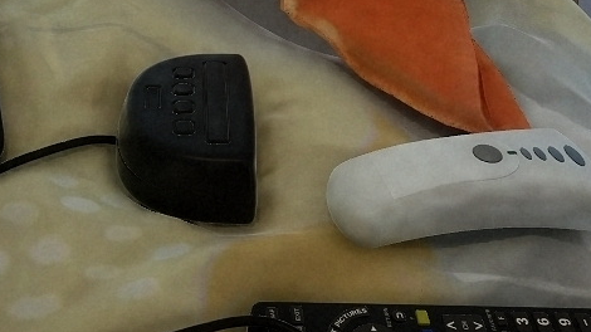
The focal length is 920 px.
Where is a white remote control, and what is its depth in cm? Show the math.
Position in the image: (390, 200)
Opposite edges: (463, 134), (470, 230)
Size in pixels = √((470 - 463)² + (230 - 134)²) = 96 px
Physical size ≈ 4.8 cm
Depth = focal length · physical size / size in pixels = 920 · 4.8 / 96 = 46.0 cm
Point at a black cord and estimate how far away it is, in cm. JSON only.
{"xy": [218, 326], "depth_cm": 35.7}
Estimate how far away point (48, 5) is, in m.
0.53
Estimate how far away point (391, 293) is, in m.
0.42
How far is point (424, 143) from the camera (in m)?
0.45
